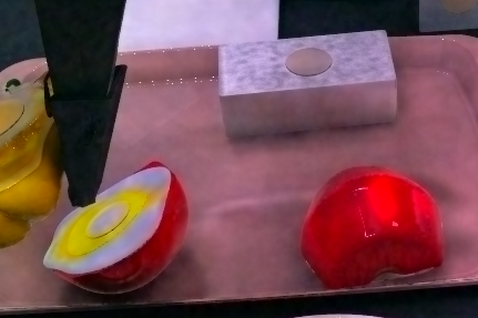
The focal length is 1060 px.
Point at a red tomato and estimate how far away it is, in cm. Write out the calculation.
Position in the image: (382, 221)
Opposite edges: (300, 237), (438, 210)
Span in the image = √((438 - 300)² + (237 - 210)²) = 141 px
True span ≈ 5.0 cm
Distance from the camera = focal length · true span / span in the image = 1060 · 5.0 / 141 = 37.6 cm
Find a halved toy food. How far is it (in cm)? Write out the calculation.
Position in the image: (152, 206)
Opposite edges: (62, 277), (187, 198)
Span in the image = √((187 - 62)² + (277 - 198)²) = 148 px
True span ≈ 4.9 cm
Distance from the camera = focal length · true span / span in the image = 1060 · 4.9 / 148 = 35.1 cm
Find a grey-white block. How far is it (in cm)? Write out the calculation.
Position in the image: (270, 98)
Opposite edges: (218, 91), (395, 75)
Span in the image = √((395 - 218)² + (91 - 75)²) = 178 px
True span ≈ 7.1 cm
Distance from the camera = focal length · true span / span in the image = 1060 · 7.1 / 178 = 42.3 cm
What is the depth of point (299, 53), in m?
0.438
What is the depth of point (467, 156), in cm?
42.4
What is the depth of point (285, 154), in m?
0.428
